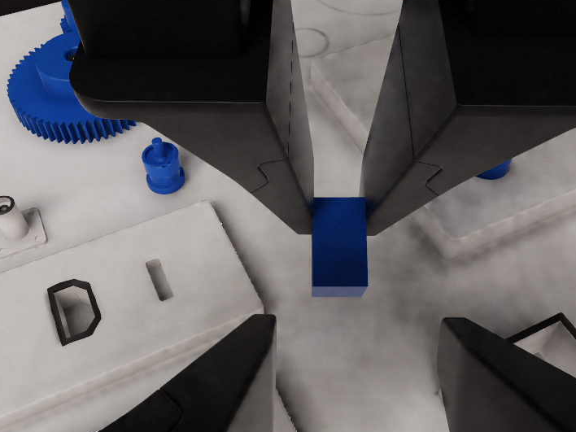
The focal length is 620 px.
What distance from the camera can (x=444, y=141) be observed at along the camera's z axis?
96 millimetres

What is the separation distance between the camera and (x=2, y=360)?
0.605 feet

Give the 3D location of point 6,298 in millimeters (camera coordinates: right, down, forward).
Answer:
(-90, 26, 198)

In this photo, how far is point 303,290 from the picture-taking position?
0.682ft

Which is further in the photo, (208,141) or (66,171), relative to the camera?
(66,171)

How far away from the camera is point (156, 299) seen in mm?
197

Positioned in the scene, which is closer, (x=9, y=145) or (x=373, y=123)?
(x=373, y=123)

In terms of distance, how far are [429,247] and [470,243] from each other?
0.049 feet

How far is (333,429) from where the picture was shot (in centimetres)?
17.9

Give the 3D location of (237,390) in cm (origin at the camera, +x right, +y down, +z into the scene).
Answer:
(-0.6, 2.1, 7.5)

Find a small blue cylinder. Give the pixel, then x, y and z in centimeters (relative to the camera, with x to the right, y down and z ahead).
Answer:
(169,173), at (-4.3, -1.5, 22.7)

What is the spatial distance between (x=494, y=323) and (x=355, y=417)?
56mm

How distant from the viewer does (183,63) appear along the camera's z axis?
91 millimetres

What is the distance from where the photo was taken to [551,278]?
21.0cm

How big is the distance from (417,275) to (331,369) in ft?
0.151

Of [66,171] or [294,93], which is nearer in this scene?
[294,93]

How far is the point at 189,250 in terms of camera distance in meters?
0.208

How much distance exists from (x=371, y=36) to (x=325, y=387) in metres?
0.177
